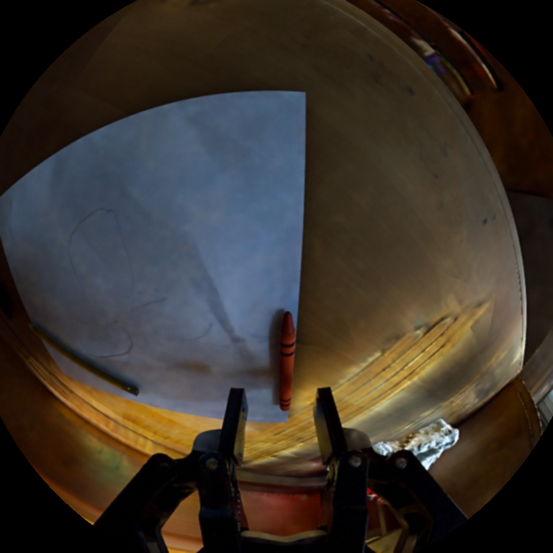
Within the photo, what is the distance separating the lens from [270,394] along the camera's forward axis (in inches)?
5.11

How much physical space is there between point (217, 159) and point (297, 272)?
5.7cm

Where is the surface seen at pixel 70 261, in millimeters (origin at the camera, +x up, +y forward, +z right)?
(10, 88, -127)

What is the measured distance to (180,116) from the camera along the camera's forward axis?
6.1 cm

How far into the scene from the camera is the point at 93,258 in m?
0.087

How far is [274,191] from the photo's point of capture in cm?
7.6

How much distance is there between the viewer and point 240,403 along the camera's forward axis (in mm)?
86

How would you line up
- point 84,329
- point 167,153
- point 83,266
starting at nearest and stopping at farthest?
point 167,153 → point 83,266 → point 84,329

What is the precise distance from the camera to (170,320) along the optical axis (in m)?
0.103

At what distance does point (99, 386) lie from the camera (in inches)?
5.82

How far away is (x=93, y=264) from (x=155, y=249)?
0.050 meters

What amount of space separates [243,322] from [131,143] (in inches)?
3.93

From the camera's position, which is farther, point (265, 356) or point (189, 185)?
point (265, 356)

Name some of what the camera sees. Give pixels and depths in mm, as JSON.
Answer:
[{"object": "red crayon", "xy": [287, 356], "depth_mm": 104}, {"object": "yellow pencil", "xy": [90, 366], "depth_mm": 125}]

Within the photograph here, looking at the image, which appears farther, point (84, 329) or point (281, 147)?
point (84, 329)

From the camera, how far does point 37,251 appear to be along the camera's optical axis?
0.275 ft

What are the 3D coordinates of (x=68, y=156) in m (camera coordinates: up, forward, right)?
(0.064, 0.061, -0.111)

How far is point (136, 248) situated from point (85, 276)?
0.052 meters
